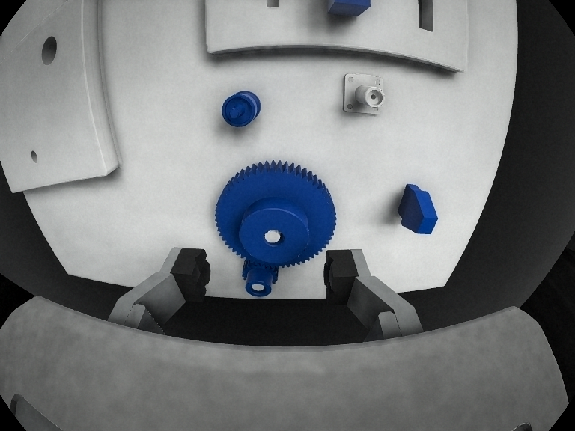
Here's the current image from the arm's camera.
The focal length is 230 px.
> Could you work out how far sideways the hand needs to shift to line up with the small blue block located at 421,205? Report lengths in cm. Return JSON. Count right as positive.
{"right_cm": 7.3}
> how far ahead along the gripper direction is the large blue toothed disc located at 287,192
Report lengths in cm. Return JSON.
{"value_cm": 2.2}
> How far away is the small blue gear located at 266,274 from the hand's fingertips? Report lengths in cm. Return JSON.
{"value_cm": 3.6}
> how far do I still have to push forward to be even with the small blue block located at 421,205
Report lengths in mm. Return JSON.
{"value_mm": 12}
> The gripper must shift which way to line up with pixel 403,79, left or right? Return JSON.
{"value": "right"}
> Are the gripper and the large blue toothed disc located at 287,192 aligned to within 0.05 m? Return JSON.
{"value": true}
